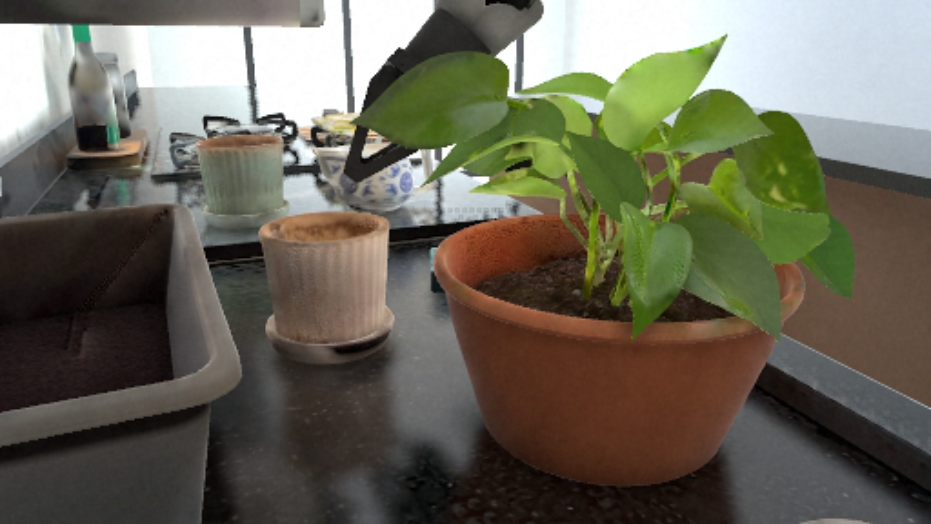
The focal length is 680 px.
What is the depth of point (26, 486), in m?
0.262
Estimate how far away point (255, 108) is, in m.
2.105
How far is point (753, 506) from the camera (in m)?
0.362
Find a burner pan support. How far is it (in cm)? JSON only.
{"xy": [277, 122], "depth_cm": 135.5}
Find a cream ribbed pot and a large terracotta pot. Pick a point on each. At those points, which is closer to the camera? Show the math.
Cream ribbed pot: pixel (344, 264), depth: about 49.3 cm
Large terracotta pot: pixel (602, 322), depth: about 31.6 cm
Compare the depths: 31.6 < 49.3
Closer to the camera: large terracotta pot
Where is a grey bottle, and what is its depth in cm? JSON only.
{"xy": [86, 104], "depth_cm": 114.9}
